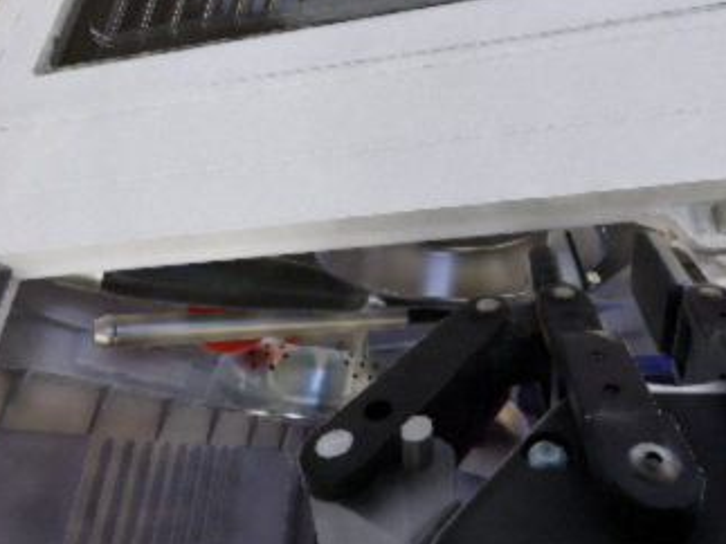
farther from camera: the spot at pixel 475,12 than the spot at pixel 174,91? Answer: no
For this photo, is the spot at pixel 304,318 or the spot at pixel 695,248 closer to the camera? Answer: spot at pixel 695,248
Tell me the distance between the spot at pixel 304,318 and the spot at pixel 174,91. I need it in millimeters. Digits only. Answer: 98
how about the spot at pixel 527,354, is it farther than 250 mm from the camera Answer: no
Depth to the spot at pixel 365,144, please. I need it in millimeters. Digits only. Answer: 127
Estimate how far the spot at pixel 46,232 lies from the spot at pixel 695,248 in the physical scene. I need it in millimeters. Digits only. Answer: 158
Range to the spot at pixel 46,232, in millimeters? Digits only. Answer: 155
